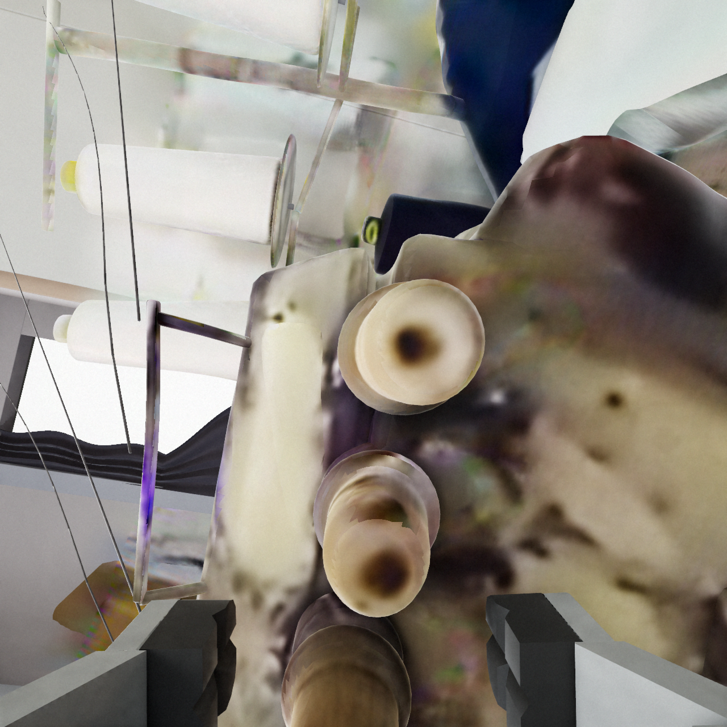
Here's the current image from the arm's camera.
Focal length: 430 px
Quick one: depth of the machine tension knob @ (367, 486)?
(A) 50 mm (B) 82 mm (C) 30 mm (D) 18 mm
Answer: (B)
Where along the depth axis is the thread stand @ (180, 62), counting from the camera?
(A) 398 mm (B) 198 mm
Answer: (A)
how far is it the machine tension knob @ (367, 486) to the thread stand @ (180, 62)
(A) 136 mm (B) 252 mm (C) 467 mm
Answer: (C)
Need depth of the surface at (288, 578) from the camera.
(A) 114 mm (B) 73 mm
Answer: (A)
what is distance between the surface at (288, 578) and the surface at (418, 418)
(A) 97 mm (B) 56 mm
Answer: (B)
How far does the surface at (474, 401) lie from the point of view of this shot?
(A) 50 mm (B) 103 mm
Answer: (B)
